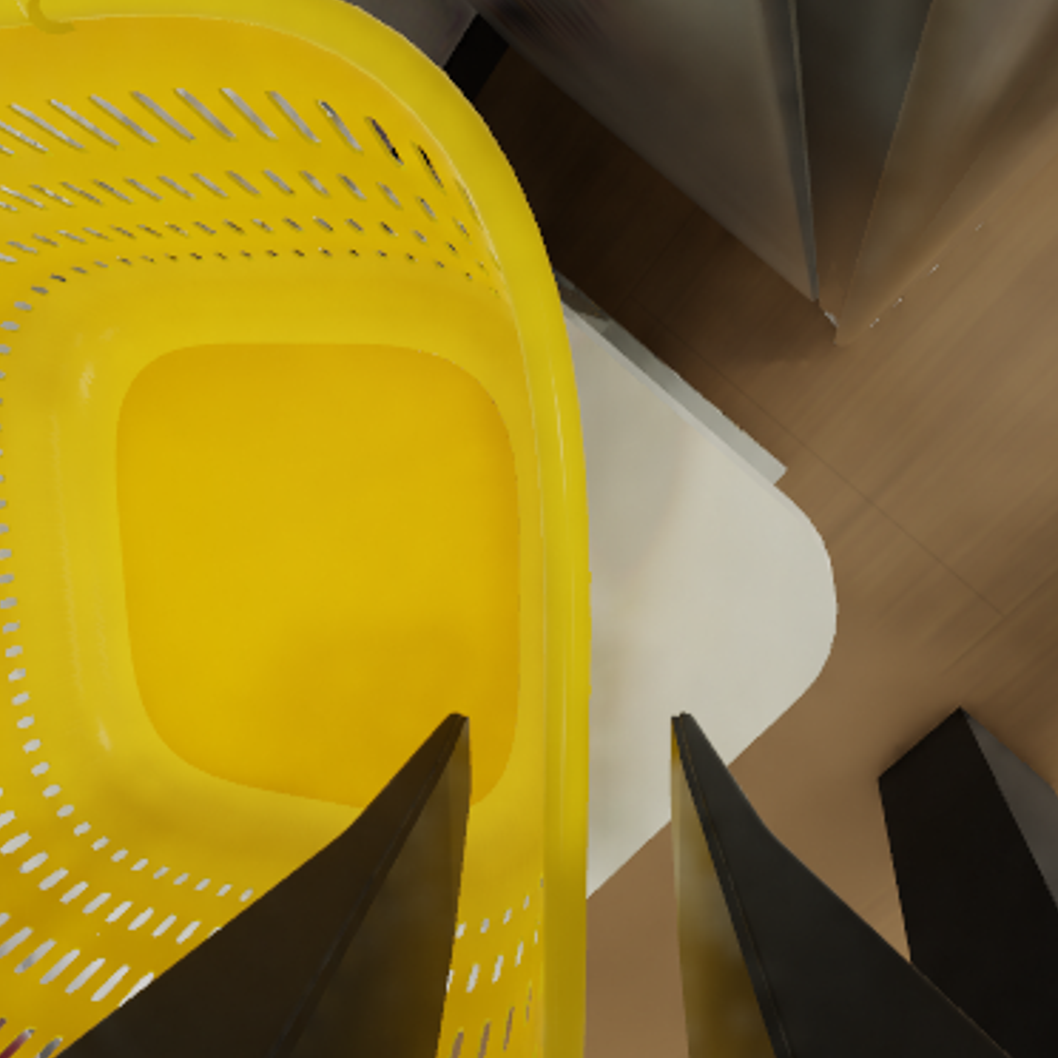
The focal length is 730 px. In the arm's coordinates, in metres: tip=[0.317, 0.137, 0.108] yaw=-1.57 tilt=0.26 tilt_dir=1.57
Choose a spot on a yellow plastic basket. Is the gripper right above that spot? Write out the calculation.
Yellow plastic basket: at (211, 510)
Where the gripper would land: (659, 614)
Gap right in the picture ≈ -0.118 m
Gap up in the picture ≈ 0.019 m
Picture right, in the arm's axes = (cos(yaw), sin(yaw)) = (cos(-1.57), sin(-1.57)) = (0.001, -1.000)
Picture up, in the arm's axes = (-sin(yaw), cos(yaw)) = (1.000, 0.001)
Move = gap right · picture right + gap up · picture up = -0.118 · (0.001, -1.000) + 0.019 · (1.000, 0.001) = (0.019, 0.118) m
Goal = tip + move = (0.317, 0.137) + (0.019, 0.118) = (0.336, 0.255) m
Length of the move = √(0.019² + 0.118²) = 0.120 m
Lined up (within 0.02 m)? 0.120 ≥ 0.02, so no
